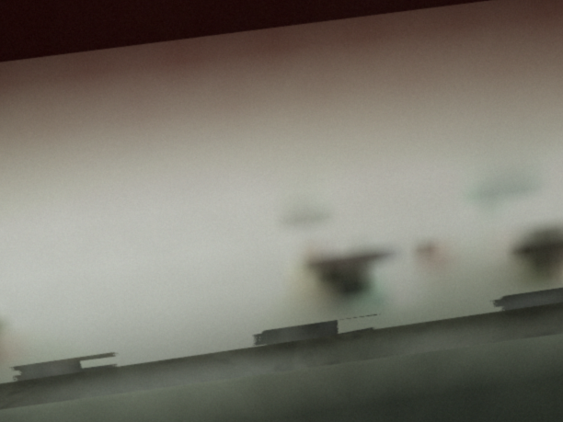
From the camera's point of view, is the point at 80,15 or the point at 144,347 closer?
the point at 80,15

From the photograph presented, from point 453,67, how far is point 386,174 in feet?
0.194

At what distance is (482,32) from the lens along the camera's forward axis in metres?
0.696

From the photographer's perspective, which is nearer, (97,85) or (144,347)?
(97,85)

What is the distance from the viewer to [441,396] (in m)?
0.759

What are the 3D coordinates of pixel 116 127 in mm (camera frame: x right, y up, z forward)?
(-76, 38, 687)

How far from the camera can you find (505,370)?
0.759 metres

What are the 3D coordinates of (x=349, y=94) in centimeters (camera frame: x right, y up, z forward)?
(3.1, 5.4, 69.7)

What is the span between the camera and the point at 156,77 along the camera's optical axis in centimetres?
68.2

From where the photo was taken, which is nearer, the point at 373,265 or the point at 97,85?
the point at 97,85

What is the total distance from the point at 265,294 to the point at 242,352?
0.101 feet

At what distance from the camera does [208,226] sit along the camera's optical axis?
0.710 meters

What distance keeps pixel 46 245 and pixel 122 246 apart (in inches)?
1.40

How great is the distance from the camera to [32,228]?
69.8 cm

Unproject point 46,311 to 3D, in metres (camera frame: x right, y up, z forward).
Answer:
(-0.112, -0.048, 0.714)

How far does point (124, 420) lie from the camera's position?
2.425ft

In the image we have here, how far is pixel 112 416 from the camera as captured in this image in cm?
73.7

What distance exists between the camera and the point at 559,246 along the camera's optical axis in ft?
2.426

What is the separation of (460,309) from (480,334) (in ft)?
0.075

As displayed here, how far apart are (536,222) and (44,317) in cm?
24.3

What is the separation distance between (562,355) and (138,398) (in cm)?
21.5
